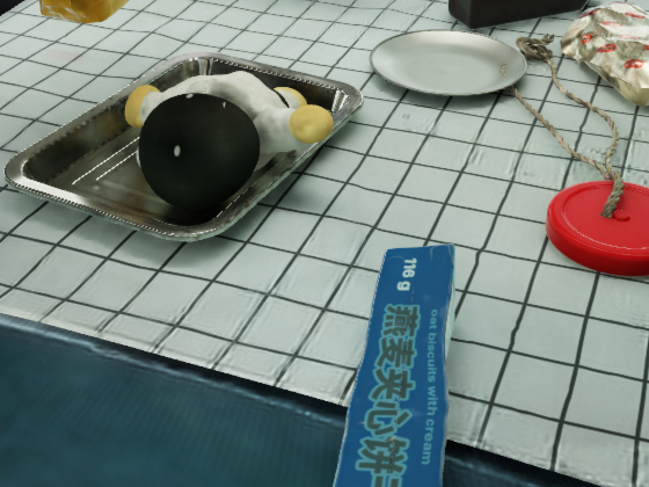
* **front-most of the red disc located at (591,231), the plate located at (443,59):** the red disc
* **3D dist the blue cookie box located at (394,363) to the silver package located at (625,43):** 461 millimetres
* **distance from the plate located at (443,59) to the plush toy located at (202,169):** 328 millimetres
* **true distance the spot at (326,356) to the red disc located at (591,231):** 197 millimetres
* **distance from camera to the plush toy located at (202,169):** 622 millimetres
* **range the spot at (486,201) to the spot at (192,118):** 209 millimetres
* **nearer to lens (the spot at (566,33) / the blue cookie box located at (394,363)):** the blue cookie box located at (394,363)
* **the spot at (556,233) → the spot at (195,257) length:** 230 millimetres
